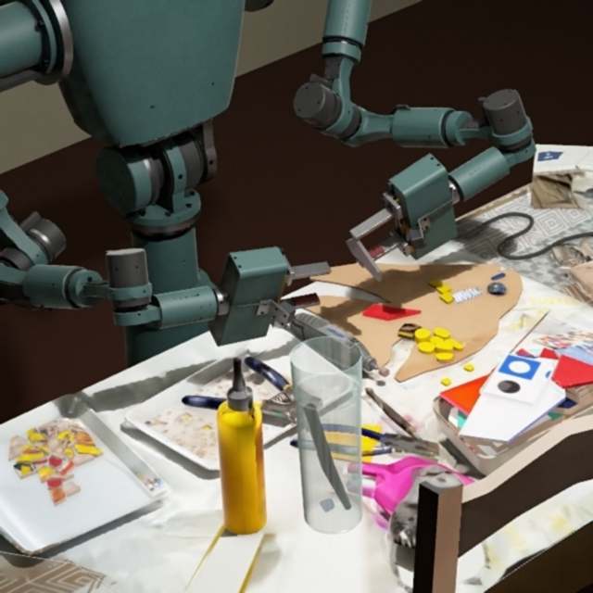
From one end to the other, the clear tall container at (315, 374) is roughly 0.8 ft.
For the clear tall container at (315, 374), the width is 0.3 ft.
